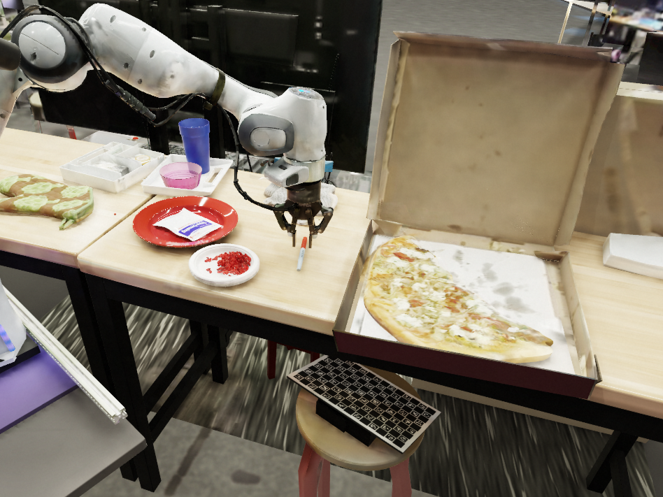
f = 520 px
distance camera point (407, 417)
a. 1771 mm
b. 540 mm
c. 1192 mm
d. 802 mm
c

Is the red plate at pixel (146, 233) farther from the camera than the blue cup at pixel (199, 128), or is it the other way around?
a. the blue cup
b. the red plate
a

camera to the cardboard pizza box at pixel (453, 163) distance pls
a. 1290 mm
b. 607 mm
a

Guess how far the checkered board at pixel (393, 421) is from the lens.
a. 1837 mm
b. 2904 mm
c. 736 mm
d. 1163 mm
d

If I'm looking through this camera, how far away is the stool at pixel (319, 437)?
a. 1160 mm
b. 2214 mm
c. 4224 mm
a

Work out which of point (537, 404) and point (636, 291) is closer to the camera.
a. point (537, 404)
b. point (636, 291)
a

